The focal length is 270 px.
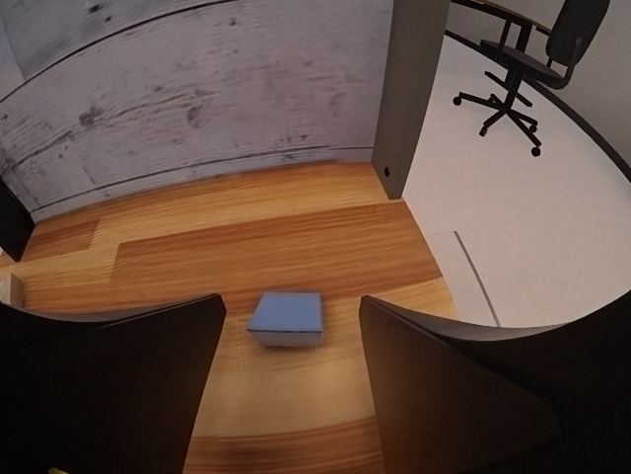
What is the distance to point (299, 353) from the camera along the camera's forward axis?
0.120 m

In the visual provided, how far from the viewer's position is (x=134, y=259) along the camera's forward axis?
149 millimetres

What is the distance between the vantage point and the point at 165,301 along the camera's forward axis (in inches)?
5.25

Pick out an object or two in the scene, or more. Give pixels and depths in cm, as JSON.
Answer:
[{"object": "blue triangular block", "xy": [302, 311], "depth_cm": 11.4}]

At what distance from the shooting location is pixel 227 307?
0.436ft

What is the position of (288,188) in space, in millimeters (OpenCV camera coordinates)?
(-19, -33, 184)

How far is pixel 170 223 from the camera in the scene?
0.545 feet

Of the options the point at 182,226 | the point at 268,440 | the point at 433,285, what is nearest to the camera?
the point at 268,440

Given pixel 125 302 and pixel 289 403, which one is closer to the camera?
pixel 289 403

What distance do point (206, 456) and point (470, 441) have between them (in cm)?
11.7

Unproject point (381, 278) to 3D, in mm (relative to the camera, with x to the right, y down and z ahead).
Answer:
(35, 23, 143)

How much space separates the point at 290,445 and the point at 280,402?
0.021 metres

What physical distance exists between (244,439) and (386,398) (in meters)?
0.074

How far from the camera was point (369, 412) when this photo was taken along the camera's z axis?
10.3 cm

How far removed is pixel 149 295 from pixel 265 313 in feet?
0.257

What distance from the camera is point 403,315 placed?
0.060m

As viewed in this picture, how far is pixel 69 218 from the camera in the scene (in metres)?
0.171

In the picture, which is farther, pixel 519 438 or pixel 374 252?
pixel 374 252
